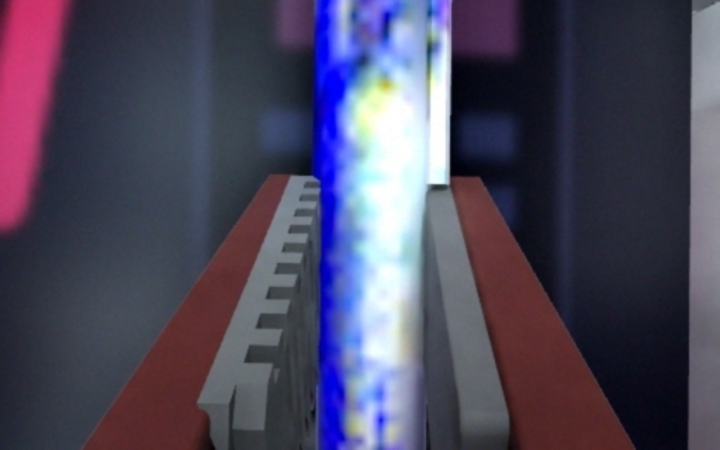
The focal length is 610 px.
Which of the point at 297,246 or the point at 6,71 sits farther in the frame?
the point at 6,71

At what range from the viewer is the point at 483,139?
0.09 metres

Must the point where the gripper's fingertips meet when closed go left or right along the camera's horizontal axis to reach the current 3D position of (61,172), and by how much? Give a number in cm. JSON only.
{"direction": "left", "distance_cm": 4.1}

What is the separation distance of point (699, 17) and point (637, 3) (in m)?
0.01

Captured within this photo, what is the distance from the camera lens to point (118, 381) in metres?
0.08

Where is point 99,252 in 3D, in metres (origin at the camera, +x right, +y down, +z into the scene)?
(-0.035, 0.004, 0.081)

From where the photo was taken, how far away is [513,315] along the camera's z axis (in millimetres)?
46

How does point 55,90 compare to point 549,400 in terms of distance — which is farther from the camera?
point 55,90

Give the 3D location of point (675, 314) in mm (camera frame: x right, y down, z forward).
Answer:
(47, 13, 91)

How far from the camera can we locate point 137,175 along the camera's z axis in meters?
0.08

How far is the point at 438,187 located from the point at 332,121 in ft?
0.05

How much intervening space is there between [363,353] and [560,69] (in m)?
0.05

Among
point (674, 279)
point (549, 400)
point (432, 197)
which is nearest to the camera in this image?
point (549, 400)

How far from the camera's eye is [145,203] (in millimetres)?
82

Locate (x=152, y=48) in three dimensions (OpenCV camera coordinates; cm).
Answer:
(-2.8, -2.4, 8.2)

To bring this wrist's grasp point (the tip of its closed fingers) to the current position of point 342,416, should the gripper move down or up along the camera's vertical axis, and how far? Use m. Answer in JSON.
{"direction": "down", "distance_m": 0.019}

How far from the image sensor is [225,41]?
83mm

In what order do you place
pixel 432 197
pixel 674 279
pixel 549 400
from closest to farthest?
pixel 549 400 → pixel 432 197 → pixel 674 279

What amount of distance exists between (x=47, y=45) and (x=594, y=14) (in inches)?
3.01

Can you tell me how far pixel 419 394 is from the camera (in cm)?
7.2

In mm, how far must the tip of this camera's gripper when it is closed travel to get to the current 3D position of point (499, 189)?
23

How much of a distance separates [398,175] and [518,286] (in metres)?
0.02

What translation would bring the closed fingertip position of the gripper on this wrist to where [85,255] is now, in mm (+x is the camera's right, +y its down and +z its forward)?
(-38, 1, 3)

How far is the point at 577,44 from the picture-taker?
9.0 cm

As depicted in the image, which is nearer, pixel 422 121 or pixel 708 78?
pixel 422 121

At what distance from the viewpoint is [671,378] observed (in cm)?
9.1
